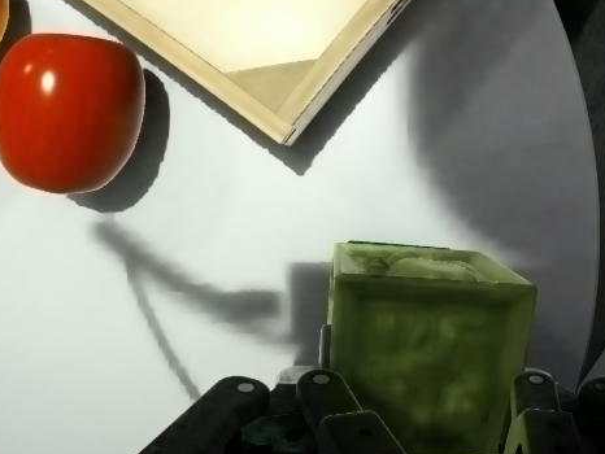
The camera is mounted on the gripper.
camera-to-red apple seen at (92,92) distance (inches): 7
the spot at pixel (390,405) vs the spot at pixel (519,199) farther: spot at pixel (519,199)
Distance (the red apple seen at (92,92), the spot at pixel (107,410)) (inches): 8
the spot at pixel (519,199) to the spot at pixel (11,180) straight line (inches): 11
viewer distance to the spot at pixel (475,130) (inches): 9
